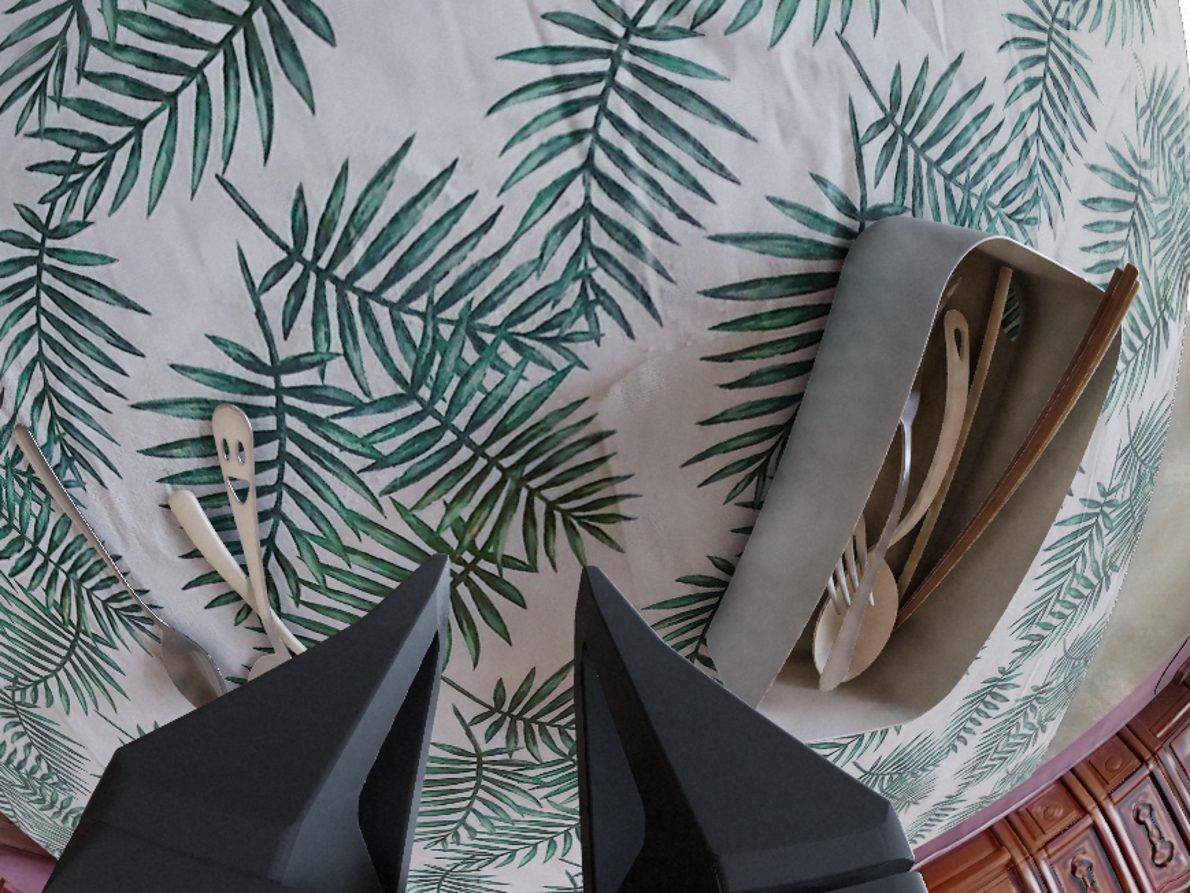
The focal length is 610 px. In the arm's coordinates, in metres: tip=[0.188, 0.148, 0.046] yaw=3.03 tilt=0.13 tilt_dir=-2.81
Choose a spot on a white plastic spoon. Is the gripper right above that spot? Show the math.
White plastic spoon: at (233, 573)
Going straight down, the gripper lands at: (493, 395)
Gap right in the picture ~ -0.100 m
Gap up in the picture ~ -0.078 m
Picture right, in the arm's axes = (cos(yaw), sin(yaw)) = (cos(3.03), sin(3.03)) = (-0.994, 0.111)
Picture up, in the arm's axes = (-sin(yaw), cos(yaw)) = (-0.111, -0.994)
Move = gap right * picture right + gap up * picture up = -0.100 * (-0.994, 0.111) + (-0.078) * (-0.111, -0.994) = (0.108, 0.066) m
Goal = tip + move = (0.188, 0.148) + (0.108, 0.066) = (0.296, 0.214) m
Length of the move = sqrt(0.108**2 + 0.066**2) = 0.127 m
Lined up (within 0.02 m)? 0.127 >= 0.02, so no
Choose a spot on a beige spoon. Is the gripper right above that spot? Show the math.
Beige spoon: at (959, 373)
Going straight down, the gripper lands at: (493, 395)
Gap right in the picture ~ 0.183 m
Gap up in the picture ~ 0.023 m
Picture right, in the arm's axes = (cos(yaw), sin(yaw)) = (cos(3.03), sin(3.03)) = (-0.994, 0.111)
Picture up, in the arm's axes = (-sin(yaw), cos(yaw)) = (-0.111, -0.994)
Move = gap right * picture right + gap up * picture up = 0.183 * (-0.994, 0.111) + 0.023 * (-0.111, -0.994) = (-0.184, -0.003) m
Goal = tip + move = (0.188, 0.148) + (-0.184, -0.003) = (0.004, 0.145) m
Length of the move = sqrt((-0.184)**2 + (-0.003)**2) = 0.184 m
Lined up (within 0.02 m)? 0.184 >= 0.02, so no
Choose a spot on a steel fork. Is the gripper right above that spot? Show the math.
Steel fork: at (826, 682)
Going straight down, the gripper lands at: (493, 395)
Gap right in the picture ~ 0.145 m
Gap up in the picture ~ -0.112 m
Picture right, in the arm's axes = (cos(yaw), sin(yaw)) = (cos(3.03), sin(3.03)) = (-0.994, 0.111)
Picture up, in the arm's axes = (-sin(yaw), cos(yaw)) = (-0.111, -0.994)
Move = gap right * picture right + gap up * picture up = 0.145 * (-0.994, 0.111) + (-0.112) * (-0.111, -0.994) = (-0.132, 0.127) m
Goal = tip + move = (0.188, 0.148) + (-0.132, 0.127) = (0.056, 0.275) m
Length of the move = sqrt((-0.132)**2 + 0.127**2) = 0.183 m
Lined up (within 0.02 m)? 0.183 >= 0.02, so no
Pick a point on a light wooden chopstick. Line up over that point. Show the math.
Light wooden chopstick: at (1004, 284)
Going straight down, the gripper lands at: (493, 395)
Gap right in the picture ~ 0.210 m
Gap up in the picture ~ 0.061 m
Picture right, in the arm's axes = (cos(yaw), sin(yaw)) = (cos(3.03), sin(3.03)) = (-0.994, 0.111)
Picture up, in the arm's axes = (-sin(yaw), cos(yaw)) = (-0.111, -0.994)
Move = gap right * picture right + gap up * picture up = 0.210 * (-0.994, 0.111) + 0.061 * (-0.111, -0.994) = (-0.216, -0.037) m
Goal = tip + move = (0.188, 0.148) + (-0.216, -0.037) = (-0.028, 0.111) m
Length of the move = sqrt((-0.216)**2 + (-0.037)**2) = 0.219 m
Already lined up (within 0.02 m)? 0.219 >= 0.02, so no
